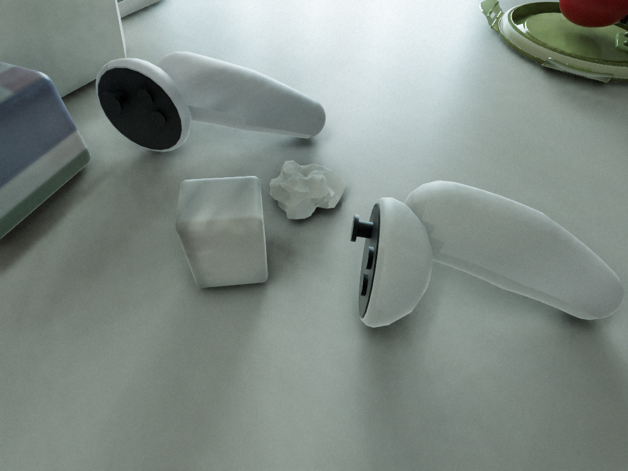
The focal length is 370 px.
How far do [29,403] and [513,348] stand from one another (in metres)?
0.20

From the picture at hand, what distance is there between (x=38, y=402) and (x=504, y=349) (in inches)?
7.71

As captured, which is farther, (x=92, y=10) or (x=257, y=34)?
(x=257, y=34)

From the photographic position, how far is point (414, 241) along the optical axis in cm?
13.6

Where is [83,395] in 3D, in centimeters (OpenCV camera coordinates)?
(-9.2, 6.4, 14.6)

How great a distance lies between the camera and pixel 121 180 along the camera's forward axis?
0.734 ft

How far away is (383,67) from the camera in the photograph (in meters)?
0.33

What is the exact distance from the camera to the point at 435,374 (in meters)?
0.16

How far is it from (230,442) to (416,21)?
433 millimetres

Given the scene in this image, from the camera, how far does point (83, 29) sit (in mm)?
271

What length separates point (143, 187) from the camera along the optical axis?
0.22m

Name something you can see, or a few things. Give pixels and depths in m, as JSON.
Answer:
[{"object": "paper ball", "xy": [314, 188], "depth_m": 0.202}, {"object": "white block", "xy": [202, 230], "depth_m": 0.145}, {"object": "white hand controller", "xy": [168, 107], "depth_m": 0.210}]

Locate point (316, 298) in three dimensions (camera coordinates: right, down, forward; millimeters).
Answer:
(1, 31, 179)

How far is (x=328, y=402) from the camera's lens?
0.488ft

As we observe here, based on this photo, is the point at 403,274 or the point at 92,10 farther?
the point at 92,10

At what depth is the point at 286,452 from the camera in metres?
0.14

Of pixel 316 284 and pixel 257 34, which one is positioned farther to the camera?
pixel 257 34

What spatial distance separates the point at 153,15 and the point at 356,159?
29.4 cm
